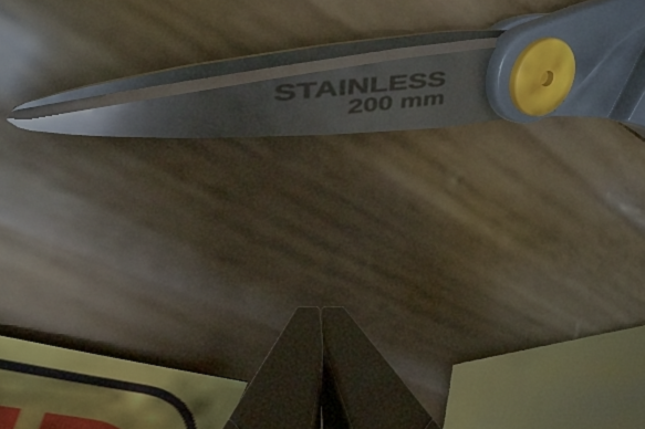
Input: Distance from the jaw tips to the grey scissors at pixel (367,77) along the approach axis in meters?
Output: 0.016 meters.
Input: How far would my fingertips travel in a straight line to get to the point at (569,412) in meters?
Output: 0.101 meters.
Input: What horizontal-and-vertical displacement aligns the gripper with the grey scissors at pixel (367,77) in meters?
Output: 0.008 meters to the right; 0.043 meters up.
Input: Where is the point at (384,11) left-right relative to the gripper fingers, and how far in meters?
Output: 0.012 meters to the right.
Input: would 0.063 meters of forward travel leave the gripper short of the point at (384,11)
Output: No.
